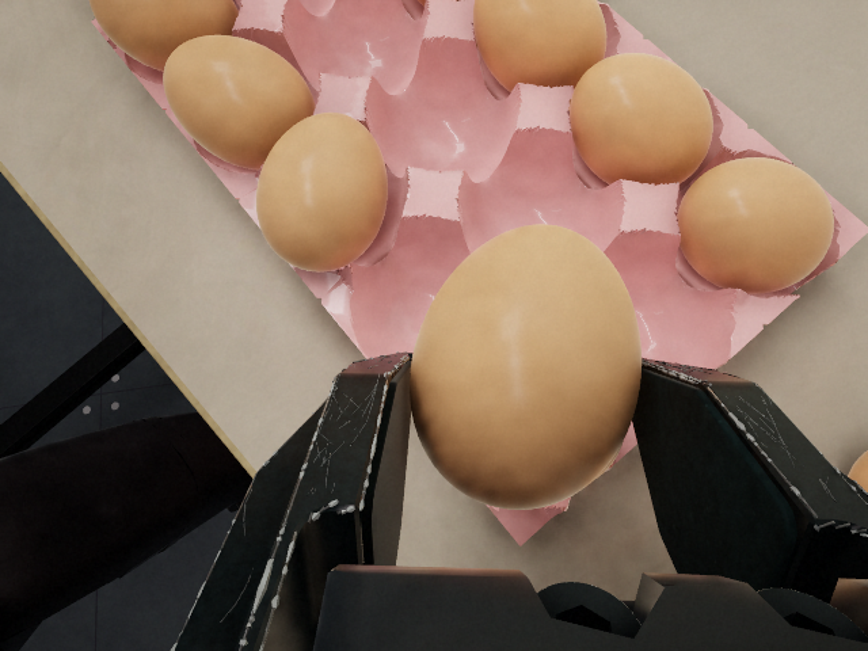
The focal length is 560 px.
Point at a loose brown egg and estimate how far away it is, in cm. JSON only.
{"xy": [490, 398], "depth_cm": 8.1}
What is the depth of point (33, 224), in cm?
112.0
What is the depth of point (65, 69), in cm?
23.1
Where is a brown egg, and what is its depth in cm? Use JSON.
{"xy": [766, 223], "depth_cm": 14.8}
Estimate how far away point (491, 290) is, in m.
0.086
